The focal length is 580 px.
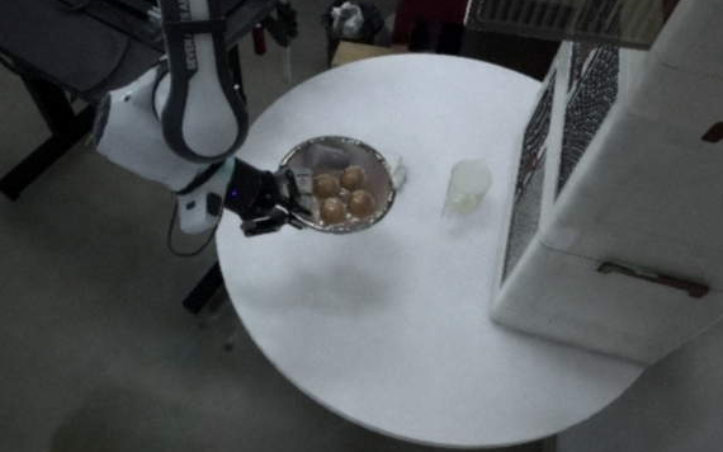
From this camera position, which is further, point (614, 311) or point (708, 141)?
point (614, 311)

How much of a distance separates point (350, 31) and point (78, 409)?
5.233ft

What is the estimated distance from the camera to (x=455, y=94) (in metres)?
1.365

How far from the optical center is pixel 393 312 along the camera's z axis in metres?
1.055

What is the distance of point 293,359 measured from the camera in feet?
3.256

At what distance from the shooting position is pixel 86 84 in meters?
1.002

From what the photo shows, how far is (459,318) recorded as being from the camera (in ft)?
3.477

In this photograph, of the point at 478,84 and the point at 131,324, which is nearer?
the point at 478,84

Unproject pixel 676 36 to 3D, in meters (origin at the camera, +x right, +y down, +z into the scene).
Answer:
(0.283, -0.170, 0.540)

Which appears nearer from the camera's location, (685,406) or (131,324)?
(685,406)

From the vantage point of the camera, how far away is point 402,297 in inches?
42.24

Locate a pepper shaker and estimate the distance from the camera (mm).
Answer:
(329, 156), 986 mm

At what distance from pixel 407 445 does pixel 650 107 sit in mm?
1294

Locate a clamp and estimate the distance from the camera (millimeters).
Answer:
[286,32], 1218 millimeters

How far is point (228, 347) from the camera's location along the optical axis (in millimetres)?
1764

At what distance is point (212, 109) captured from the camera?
2.111ft

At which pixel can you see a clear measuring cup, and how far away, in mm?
(467, 194), 1109 mm

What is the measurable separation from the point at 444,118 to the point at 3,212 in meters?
1.554

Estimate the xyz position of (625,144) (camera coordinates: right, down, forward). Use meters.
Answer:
(0.287, -0.088, 0.648)

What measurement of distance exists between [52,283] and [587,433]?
1.617m
